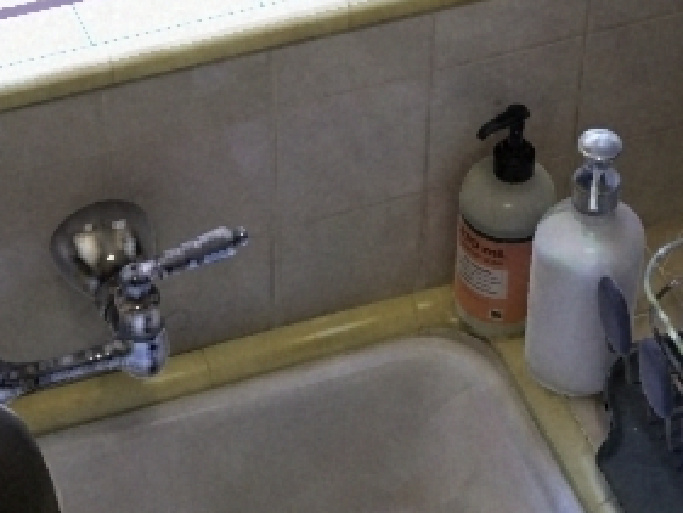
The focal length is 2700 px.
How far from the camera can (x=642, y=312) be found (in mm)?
1866

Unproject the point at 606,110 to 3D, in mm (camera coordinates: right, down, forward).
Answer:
(179, -98, 1817)

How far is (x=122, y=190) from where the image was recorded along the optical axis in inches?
67.15

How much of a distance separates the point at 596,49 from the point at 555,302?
0.170m

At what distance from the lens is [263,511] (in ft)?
6.223

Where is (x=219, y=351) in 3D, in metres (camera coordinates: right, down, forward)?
(-0.082, 0.064, 1.838)

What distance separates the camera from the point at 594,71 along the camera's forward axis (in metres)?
1.785

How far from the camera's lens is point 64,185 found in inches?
66.32

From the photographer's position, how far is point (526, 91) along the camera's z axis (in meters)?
1.775

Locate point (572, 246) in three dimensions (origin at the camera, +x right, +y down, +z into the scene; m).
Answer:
(0.147, -0.006, 1.719)

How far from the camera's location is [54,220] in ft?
5.585

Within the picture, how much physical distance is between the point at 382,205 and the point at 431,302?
105mm

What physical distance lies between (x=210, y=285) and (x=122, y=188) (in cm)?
12.2

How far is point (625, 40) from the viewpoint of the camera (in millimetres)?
1775

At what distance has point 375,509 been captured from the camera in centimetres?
193.1
